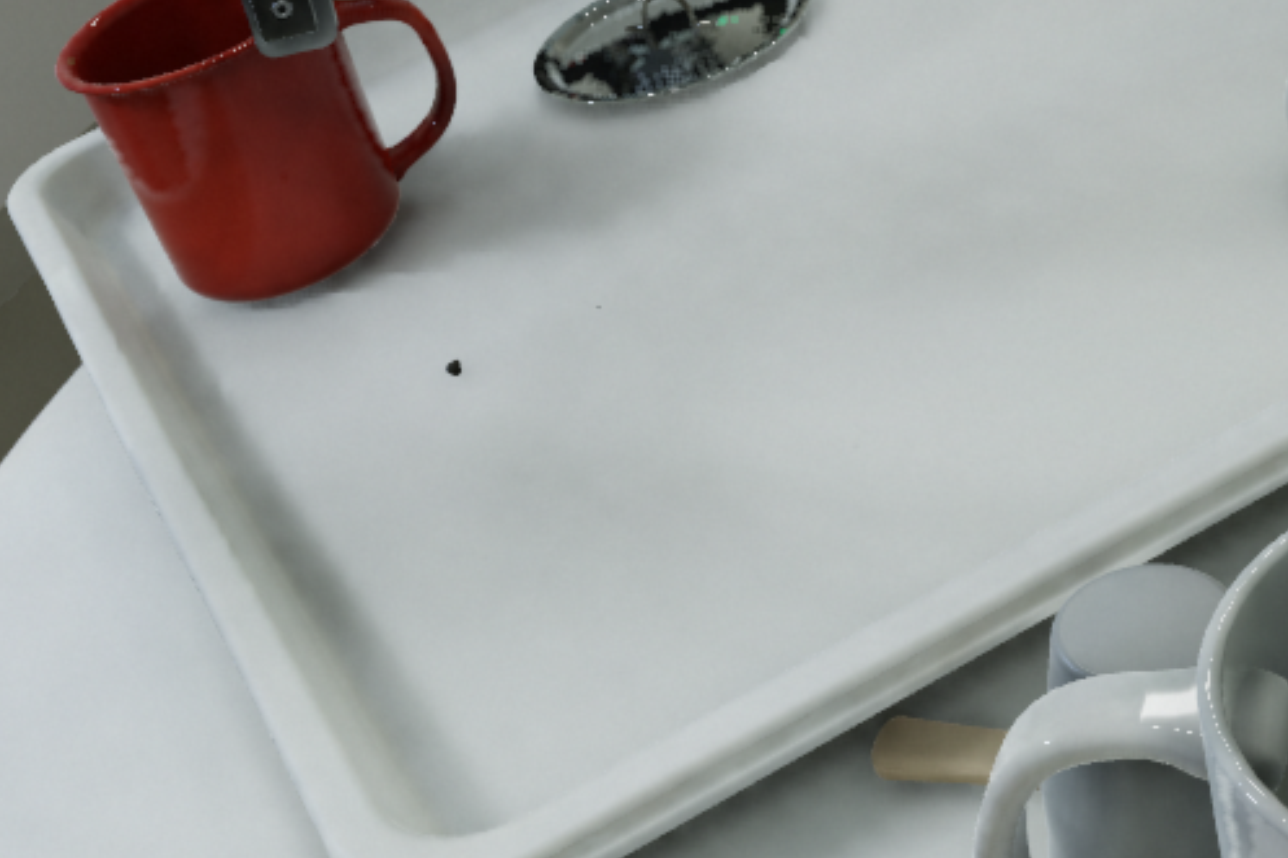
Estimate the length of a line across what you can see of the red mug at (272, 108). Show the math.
Physical size ≈ 10.7 cm
Endpoints: (135, 192), (425, 15)
Size in pixels = √((425 − 135)² + (192 − 15)²) = 340 px
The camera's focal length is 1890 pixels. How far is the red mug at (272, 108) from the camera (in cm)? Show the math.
Depth = focal length × physical size / size in pixels = 1890 × 10.7 / 340 = 59.5 cm
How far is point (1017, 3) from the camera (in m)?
0.603
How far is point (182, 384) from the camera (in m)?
0.584
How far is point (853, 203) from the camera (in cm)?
54.3
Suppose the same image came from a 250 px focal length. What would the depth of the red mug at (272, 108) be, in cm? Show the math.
Depth = focal length × physical size / size in pixels = 250 × 10.7 / 340 = 7.9 cm
